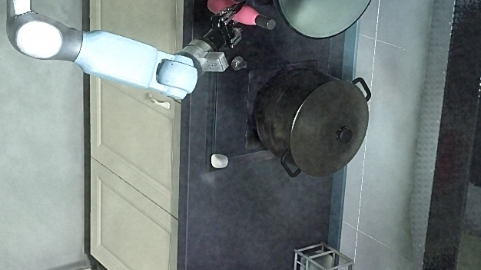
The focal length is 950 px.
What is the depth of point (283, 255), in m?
2.92
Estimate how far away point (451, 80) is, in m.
1.94
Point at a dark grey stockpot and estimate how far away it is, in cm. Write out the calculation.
Location: (320, 144)
Edge pixels: (256, 116), (366, 132)
Size in the image = sqrt((366 - 256)^2 + (132 - 116)^2) = 111 px
True size ≈ 30.5 cm
Depth = focal length * true size / size in the image = 950 * 30.5 / 111 = 261.0 cm
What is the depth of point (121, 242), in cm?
312.2
